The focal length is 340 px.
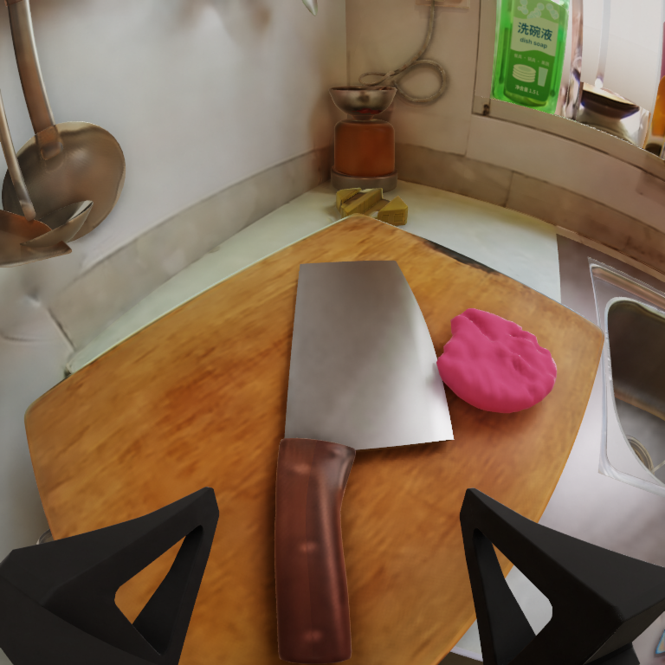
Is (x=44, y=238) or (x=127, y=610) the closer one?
(x=127, y=610)

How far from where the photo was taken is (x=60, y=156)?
0.17m

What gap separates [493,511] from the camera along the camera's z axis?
7.7cm

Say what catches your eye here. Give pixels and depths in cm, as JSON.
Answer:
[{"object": "orange canister", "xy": [356, 147], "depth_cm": 46.0}, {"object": "green dish soap bottle", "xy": [522, 59], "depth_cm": 32.4}, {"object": "small steel bowl", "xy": [349, 97], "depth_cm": 41.3}, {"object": "steel cleaver", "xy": [382, 394], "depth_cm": 19.8}, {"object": "metal ladle", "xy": [65, 216], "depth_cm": 20.1}]

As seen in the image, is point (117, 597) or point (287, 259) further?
point (287, 259)

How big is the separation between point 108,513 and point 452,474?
0.20 meters

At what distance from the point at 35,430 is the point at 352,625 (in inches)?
10.04

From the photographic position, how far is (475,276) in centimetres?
29.5

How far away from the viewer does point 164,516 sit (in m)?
0.07

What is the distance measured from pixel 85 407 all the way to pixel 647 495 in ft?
1.41

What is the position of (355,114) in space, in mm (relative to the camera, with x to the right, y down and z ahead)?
(36, -341, 448)

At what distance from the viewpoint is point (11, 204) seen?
160mm

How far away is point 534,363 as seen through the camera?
0.19 metres

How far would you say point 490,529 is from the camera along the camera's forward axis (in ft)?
0.25

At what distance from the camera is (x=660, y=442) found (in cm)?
34.1

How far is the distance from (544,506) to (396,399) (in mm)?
111

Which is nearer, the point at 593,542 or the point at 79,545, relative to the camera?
the point at 79,545

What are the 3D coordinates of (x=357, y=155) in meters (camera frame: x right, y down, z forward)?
(0.038, -0.274, 0.469)
